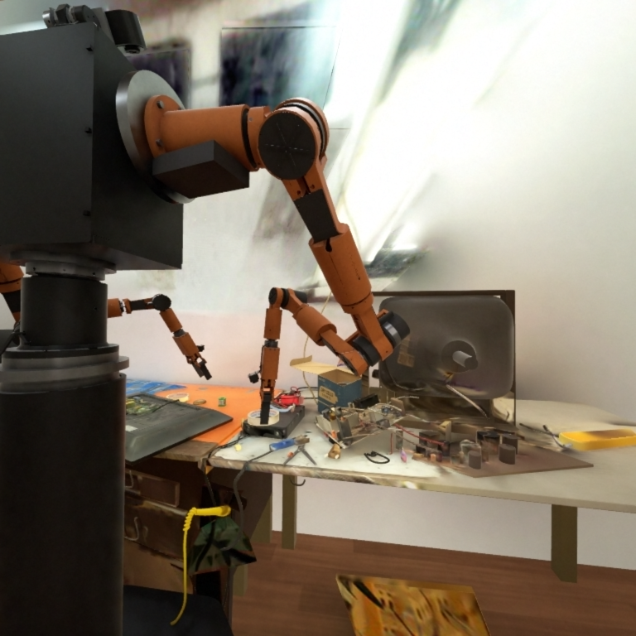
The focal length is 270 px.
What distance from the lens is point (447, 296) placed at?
0.996 m

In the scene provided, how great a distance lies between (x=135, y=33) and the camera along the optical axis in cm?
46.9

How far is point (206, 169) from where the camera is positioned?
0.357 m

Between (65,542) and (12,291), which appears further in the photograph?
(12,291)

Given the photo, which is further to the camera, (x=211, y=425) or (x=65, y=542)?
(x=211, y=425)

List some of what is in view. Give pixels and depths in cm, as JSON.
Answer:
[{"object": "circuit board chassis", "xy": [344, 431], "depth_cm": 73.0}]

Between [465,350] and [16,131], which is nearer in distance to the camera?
[16,131]

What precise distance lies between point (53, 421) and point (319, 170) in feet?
1.594

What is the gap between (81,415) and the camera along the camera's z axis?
387 mm

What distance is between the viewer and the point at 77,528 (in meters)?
0.384

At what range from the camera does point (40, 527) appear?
0.361m

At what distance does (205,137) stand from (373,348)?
0.422 meters

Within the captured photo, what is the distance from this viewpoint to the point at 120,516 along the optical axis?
17.72 inches

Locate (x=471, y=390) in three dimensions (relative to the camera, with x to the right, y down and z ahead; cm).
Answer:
(49.5, 23.4, 87.7)

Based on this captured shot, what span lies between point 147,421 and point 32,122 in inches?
30.70

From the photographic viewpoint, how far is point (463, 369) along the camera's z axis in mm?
753

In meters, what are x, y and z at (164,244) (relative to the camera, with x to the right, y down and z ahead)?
(-0.256, -0.122, 0.454)

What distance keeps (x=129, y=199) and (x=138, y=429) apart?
68.6 centimetres
